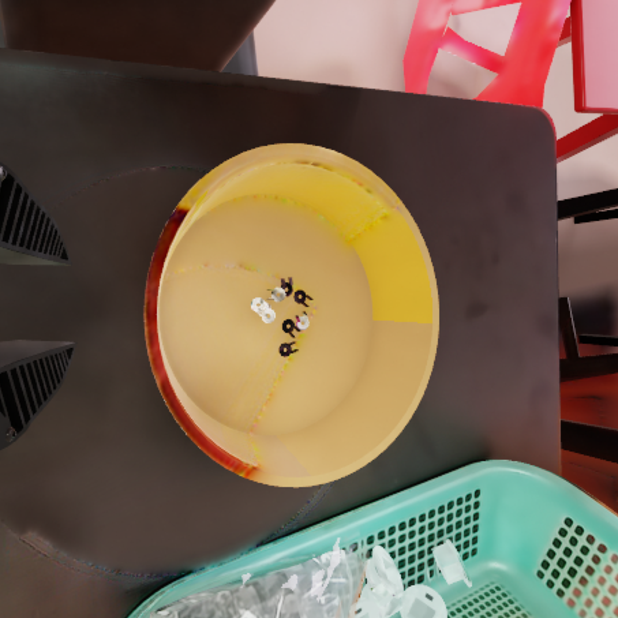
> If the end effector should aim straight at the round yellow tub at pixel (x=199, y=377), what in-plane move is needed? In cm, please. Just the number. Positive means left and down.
(-3, 5)
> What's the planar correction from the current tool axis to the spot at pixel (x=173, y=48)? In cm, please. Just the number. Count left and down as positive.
(0, -19)
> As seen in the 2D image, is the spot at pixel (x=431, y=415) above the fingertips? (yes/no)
No.
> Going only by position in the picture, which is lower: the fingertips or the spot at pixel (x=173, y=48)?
The fingertips.
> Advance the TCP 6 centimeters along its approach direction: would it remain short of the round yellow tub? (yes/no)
Yes.
